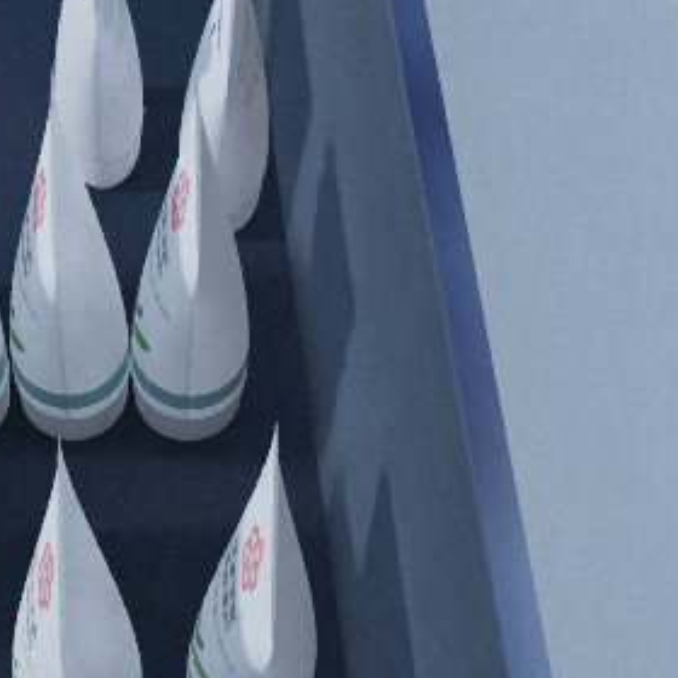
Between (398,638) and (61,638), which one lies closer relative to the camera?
(61,638)

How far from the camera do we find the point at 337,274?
53.6 cm

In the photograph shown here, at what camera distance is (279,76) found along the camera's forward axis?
0.637 metres

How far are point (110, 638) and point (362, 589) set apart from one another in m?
0.089

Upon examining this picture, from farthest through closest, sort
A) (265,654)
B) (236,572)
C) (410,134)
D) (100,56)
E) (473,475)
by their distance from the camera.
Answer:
(100,56), (236,572), (265,654), (410,134), (473,475)

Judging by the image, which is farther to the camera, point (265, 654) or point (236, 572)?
point (236, 572)

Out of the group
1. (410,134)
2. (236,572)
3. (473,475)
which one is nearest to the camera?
(473,475)

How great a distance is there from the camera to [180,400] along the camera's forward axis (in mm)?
583

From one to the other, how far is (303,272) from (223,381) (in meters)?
0.057

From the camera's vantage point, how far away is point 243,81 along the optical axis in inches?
22.41

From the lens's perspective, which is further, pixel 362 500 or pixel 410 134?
pixel 362 500

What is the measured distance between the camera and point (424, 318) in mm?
407

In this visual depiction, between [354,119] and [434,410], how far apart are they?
0.108 metres

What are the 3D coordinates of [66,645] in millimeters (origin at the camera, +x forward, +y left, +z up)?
(438, 65, -73)

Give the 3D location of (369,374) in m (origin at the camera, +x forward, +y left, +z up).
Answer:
(0.493, -0.008, -0.009)

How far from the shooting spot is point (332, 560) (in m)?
0.601

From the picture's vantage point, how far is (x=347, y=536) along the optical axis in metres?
0.561

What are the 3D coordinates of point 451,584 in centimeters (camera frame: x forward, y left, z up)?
(40.2, -2.5, -5.4)

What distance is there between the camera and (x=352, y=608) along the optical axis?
56.4 centimetres

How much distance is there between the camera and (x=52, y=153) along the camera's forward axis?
1.592 ft

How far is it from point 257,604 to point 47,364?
0.437 ft

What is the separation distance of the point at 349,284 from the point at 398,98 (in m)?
0.105

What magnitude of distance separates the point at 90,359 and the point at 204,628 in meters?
0.095
